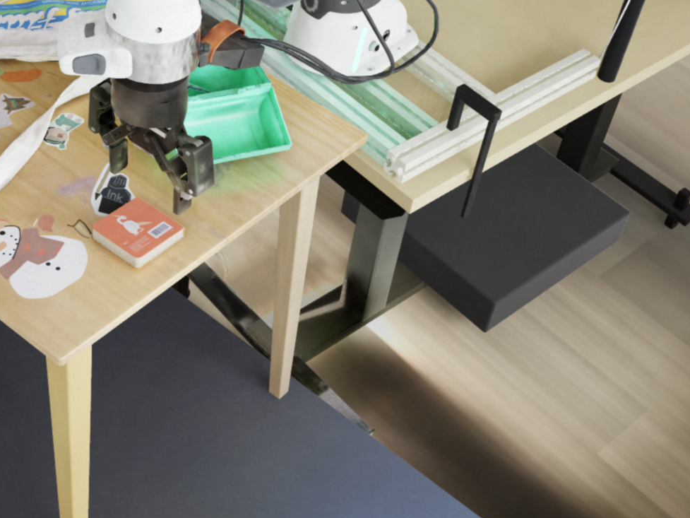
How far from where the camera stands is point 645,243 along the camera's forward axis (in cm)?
284.2

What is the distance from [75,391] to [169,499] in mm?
430

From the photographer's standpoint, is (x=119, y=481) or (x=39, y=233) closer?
(x=39, y=233)

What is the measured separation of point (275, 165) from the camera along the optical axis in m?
1.390

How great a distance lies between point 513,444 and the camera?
235.8 centimetres

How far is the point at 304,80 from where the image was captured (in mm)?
1799

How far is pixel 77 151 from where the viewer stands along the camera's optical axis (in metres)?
1.357

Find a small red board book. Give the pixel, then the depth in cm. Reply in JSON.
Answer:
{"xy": [158, 232], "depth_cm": 126.4}

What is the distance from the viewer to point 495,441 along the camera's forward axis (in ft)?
7.736

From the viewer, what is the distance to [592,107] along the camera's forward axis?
196.3 cm

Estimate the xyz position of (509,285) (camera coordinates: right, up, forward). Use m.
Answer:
(0.336, -0.053, 2.418)

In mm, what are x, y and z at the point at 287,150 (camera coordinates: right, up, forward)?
(-69, 128, 1410)

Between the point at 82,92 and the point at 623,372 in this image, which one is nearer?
the point at 82,92

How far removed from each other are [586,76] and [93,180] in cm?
95.2

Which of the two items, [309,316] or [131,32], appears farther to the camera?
[309,316]

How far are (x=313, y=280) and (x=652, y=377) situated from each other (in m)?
0.759

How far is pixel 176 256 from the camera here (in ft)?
4.148

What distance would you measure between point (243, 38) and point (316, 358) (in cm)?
133.2
